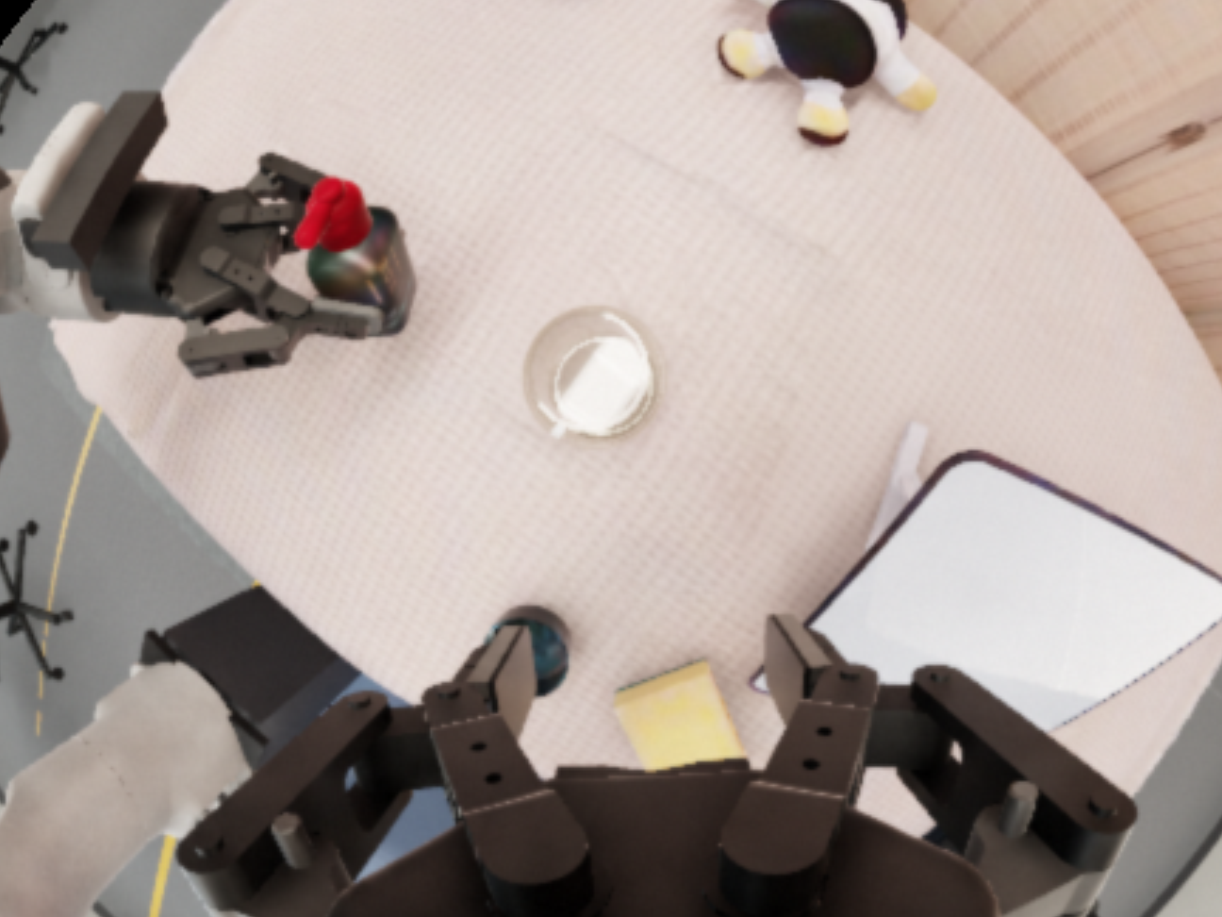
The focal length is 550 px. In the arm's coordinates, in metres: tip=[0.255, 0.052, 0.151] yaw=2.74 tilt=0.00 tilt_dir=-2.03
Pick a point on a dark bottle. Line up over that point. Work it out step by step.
Dark bottle: at (340, 273)
Where the gripper would land: (643, 517)
Offset right in the image ≈ -0.134 m
Offset up in the image ≈ 0.143 m
Image right, in the arm's axes = (cos(yaw), sin(yaw)) = (cos(2.74), sin(2.74)) = (-0.920, 0.391)
Image up, in the arm's axes = (-sin(yaw), cos(yaw)) = (-0.391, -0.920)
Move = offset right × image right + offset up × image up = -0.134 × (-0.920, 0.391) + 0.143 × (-0.391, -0.920) = (0.067, -0.184) m
Goal = tip + move = (0.255, 0.052) + (0.067, -0.184) = (0.322, -0.132) m
Distance to move = √(0.067² + (-0.184)²) = 0.196 m
Lined up before the move (within 0.02 m)? 0.196 ≥ 0.02, so no
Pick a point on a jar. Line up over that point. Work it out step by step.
Jar: at (609, 372)
Where the gripper would land: (643, 517)
Offset right in the image ≈ -0.018 m
Offset up in the image ≈ 0.096 m
Image right, in the arm's axes = (cos(yaw), sin(yaw)) = (cos(2.74), sin(2.74)) = (-0.920, 0.391)
Image up, in the arm's axes = (-sin(yaw), cos(yaw)) = (-0.391, -0.920)
Move = offset right × image right + offset up × image up = -0.018 × (-0.920, 0.391) + 0.096 × (-0.391, -0.920) = (-0.021, -0.095) m
Goal = tip + move = (0.255, 0.052) + (-0.021, -0.095) = (0.234, -0.043) m
Distance to move = √((-0.021)² + (-0.095)²) = 0.097 m
Lined up before the move (within 0.02 m)? 0.097 ≥ 0.02, so no
